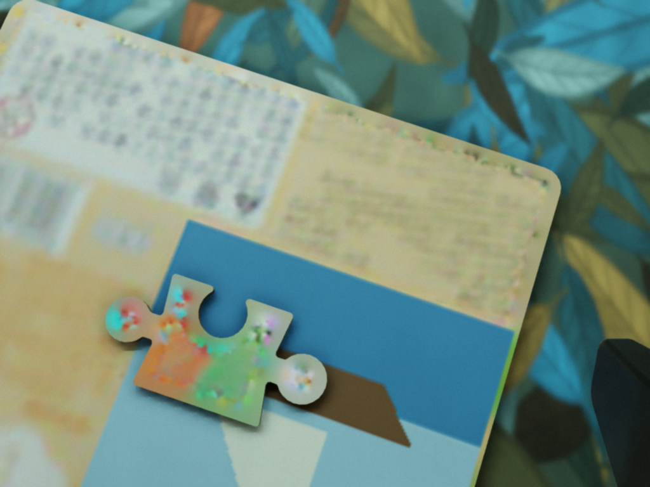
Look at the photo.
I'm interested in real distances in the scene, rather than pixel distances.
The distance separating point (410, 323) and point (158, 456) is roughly 0.06 m.
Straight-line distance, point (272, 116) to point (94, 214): 0.05 m.
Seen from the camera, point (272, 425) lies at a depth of 0.17 m.
